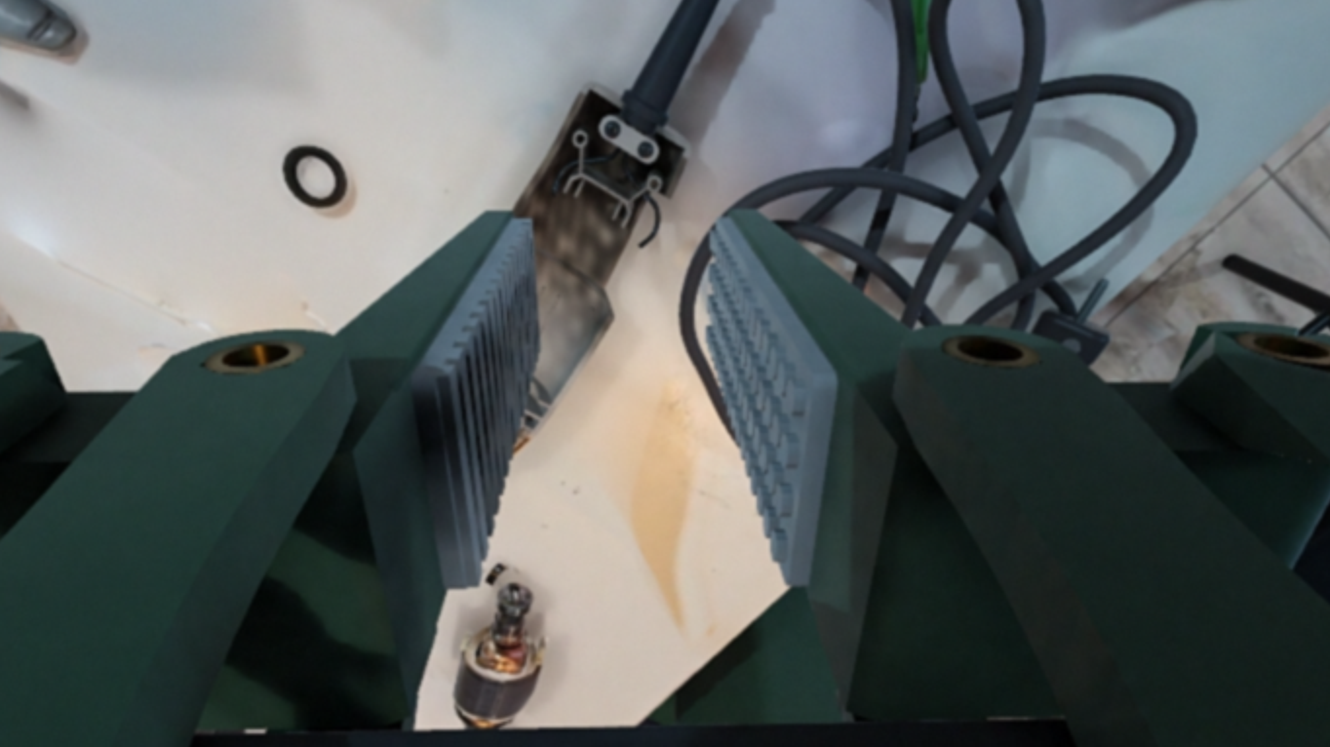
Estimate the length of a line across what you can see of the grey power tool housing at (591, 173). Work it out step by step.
Real size ≈ 4.0 cm
Edge pixels: (548, 152), (656, 205)
Apparent size = √((656 - 548)² + (205 - 152)²) = 120 px
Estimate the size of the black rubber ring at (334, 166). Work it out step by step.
Real size ≈ 2.3 cm
Edge pixels: (284, 177), (346, 177)
Apparent size = 346 - 284 = 62 px
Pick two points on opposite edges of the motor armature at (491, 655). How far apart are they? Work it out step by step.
Real size ≈ 4.2 cm
Edge pixels: (460, 647), (539, 669)
Apparent size = √((539 - 460)² + (669 - 647)²) = 82 px
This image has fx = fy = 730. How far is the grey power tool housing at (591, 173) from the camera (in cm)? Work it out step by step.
Distance = focal length × real size / apparent size = 730 × 4.0 / 120 = 24.3 cm
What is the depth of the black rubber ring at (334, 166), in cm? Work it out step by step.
Distance = focal length × real size / apparent size = 730 × 2.3 / 62 = 27.1 cm
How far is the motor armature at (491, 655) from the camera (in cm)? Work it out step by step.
Distance = focal length × real size / apparent size = 730 × 4.2 / 82 = 37.4 cm
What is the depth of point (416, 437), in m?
0.060
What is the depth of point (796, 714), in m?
0.691
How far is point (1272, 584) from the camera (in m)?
0.027
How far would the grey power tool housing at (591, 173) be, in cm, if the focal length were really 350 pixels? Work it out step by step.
Distance = focal length × real size / apparent size = 350 × 4.0 / 120 = 11.7 cm
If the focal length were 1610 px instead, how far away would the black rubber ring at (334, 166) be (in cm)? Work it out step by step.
Distance = focal length × real size / apparent size = 1610 × 2.3 / 62 = 59.7 cm
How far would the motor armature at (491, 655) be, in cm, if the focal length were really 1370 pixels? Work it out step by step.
Distance = focal length × real size / apparent size = 1370 × 4.2 / 82 = 70.2 cm
